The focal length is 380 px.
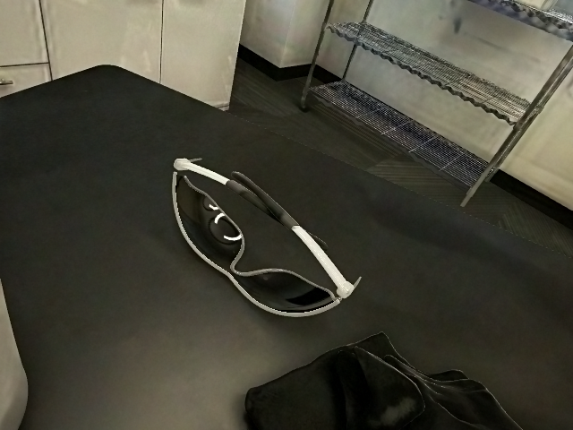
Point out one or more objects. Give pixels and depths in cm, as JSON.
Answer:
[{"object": "glasses", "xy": [307, 299], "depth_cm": 24.7}]

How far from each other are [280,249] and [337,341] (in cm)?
8.2

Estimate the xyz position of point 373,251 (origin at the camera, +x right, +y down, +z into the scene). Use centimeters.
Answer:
(7.2, 3.0, 31.4)

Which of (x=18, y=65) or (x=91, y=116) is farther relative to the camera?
(x=18, y=65)

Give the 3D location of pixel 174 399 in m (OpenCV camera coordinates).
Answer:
(-0.057, 0.094, 0.194)

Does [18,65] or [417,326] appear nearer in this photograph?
[417,326]

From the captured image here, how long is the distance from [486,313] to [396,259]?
0.253ft

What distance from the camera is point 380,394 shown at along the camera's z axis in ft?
0.60

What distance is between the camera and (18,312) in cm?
20.9

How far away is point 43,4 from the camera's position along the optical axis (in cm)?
126.4

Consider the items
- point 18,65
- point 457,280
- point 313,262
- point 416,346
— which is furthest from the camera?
point 18,65

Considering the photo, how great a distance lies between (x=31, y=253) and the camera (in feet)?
0.78

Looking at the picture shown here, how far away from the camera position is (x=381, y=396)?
18.2 cm

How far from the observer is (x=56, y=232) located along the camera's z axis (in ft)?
0.83

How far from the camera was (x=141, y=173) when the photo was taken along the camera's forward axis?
319 mm

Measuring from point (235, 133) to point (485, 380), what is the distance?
0.31m

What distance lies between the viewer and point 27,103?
35.6cm

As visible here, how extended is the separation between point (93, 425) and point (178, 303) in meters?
0.08
